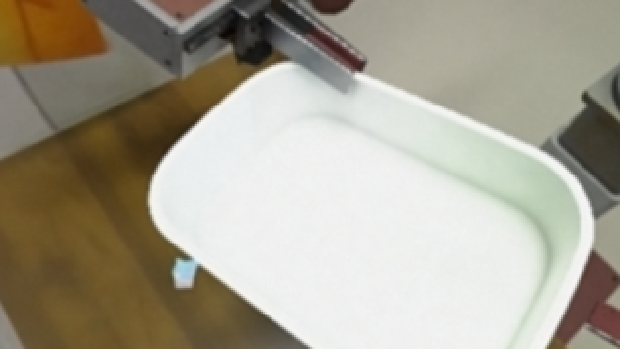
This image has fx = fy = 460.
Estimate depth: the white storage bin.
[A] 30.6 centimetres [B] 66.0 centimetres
A
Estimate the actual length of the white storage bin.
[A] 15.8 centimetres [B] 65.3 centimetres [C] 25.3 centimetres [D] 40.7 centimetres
C
